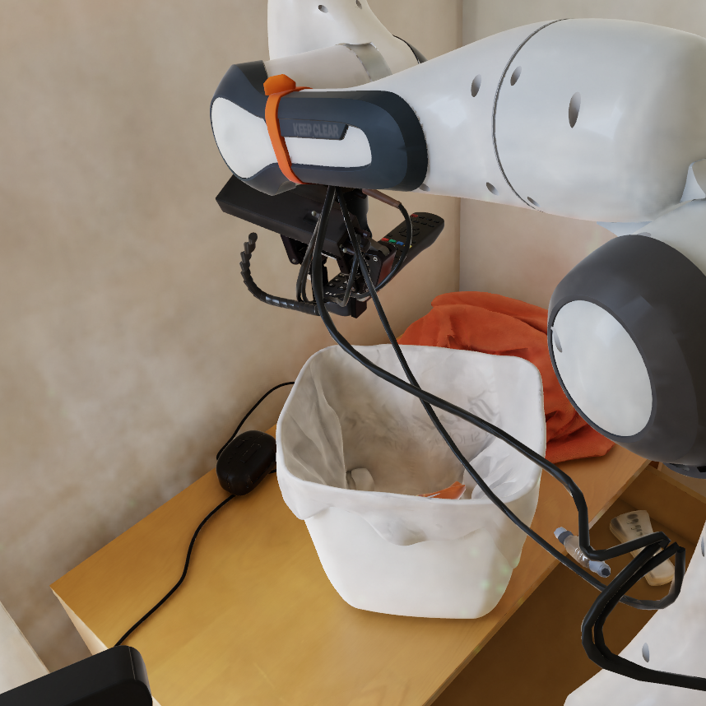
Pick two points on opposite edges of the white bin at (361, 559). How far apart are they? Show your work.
True span ≈ 21.5 cm
Edges: (317, 554), (509, 581)
Span in the image = √((509 − 317)² + (581 − 554)²) = 194 px
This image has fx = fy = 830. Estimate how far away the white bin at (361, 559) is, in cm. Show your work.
Distance = focal length × true span / span in the image = 830 × 21.5 / 194 = 92.0 cm
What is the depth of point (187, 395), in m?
1.148
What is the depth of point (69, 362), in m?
0.968
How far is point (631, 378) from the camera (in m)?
0.357
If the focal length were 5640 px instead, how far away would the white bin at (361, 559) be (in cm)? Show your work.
Distance = focal length × true span / span in the image = 5640 × 21.5 / 194 = 625.1 cm
